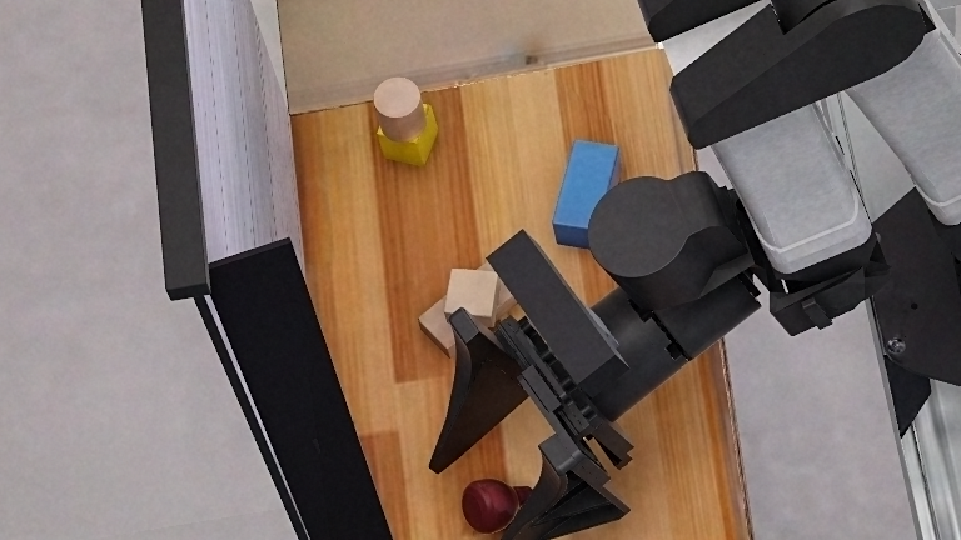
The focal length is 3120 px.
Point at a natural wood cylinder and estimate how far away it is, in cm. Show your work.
Pixel: (397, 106)
Opposite edges: (391, 77), (408, 141)
Size in the image = √((408 − 391)² + (141 − 77)²) = 66 px
Real size ≈ 4.0 cm
Depth = focal length × real size ÷ size in the image = 3120 × 4.0 ÷ 66 = 189.1 cm
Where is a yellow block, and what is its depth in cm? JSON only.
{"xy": [408, 150], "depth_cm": 188.4}
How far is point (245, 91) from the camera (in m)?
1.714
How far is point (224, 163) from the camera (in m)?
1.574
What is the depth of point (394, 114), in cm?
184.8
